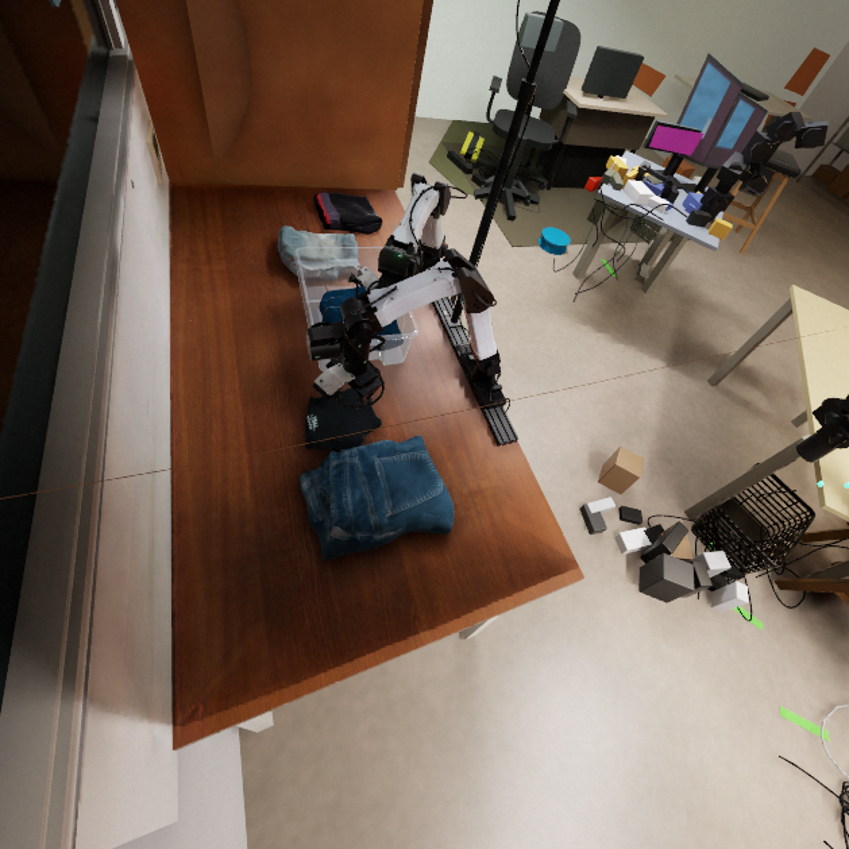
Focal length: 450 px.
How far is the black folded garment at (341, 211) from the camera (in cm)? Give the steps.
Real size: about 22.8 cm
Edges: (316, 209), (379, 216)
Apparent size = sqrt((379 - 316)^2 + (216 - 209)^2) = 63 px
Depth = focal length * real size / apparent size = 450 * 22.8 / 63 = 162.9 cm
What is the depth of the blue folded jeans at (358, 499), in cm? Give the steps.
Real size: about 29.5 cm
Edges: (307, 510), (442, 481)
Apparent size = sqrt((442 - 307)^2 + (510 - 481)^2) = 138 px
Depth = focal length * real size / apparent size = 450 * 29.5 / 138 = 96.2 cm
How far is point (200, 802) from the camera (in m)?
0.811
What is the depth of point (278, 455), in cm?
104.5
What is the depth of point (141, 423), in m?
0.806
